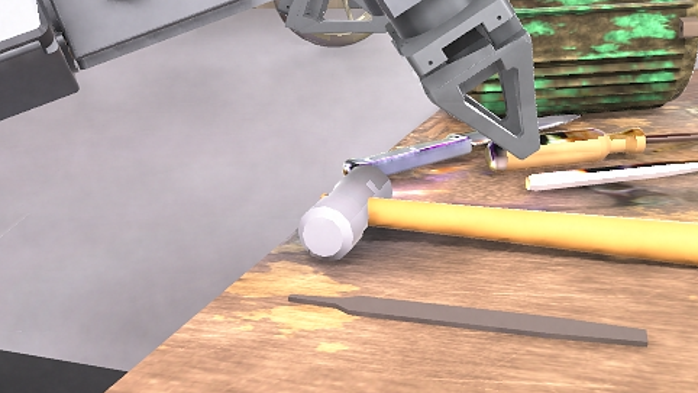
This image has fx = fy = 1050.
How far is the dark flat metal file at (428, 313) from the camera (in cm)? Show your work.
True size ≈ 19.8 cm
Edge pixels: (288, 298), (647, 338)
Apparent size = √((647 − 288)² + (338 − 298)²) = 361 px
Depth = focal length × true size / apparent size = 1050 × 19.8 / 361 = 57.6 cm
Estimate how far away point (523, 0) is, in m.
0.88
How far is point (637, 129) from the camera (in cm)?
83.5
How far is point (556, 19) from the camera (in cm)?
87.9
